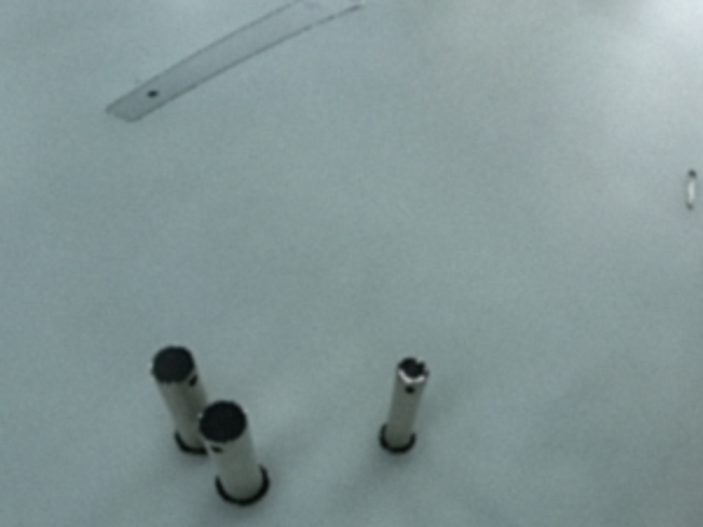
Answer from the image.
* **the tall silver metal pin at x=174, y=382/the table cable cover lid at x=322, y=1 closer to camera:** tall silver metal pin
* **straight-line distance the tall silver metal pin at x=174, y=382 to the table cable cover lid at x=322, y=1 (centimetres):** 50.4
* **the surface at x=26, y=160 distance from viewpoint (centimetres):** 42.2
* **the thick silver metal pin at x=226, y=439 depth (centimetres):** 20.6
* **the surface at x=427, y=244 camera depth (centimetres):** 36.5
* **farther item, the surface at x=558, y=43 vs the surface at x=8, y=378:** surface at x=558, y=43
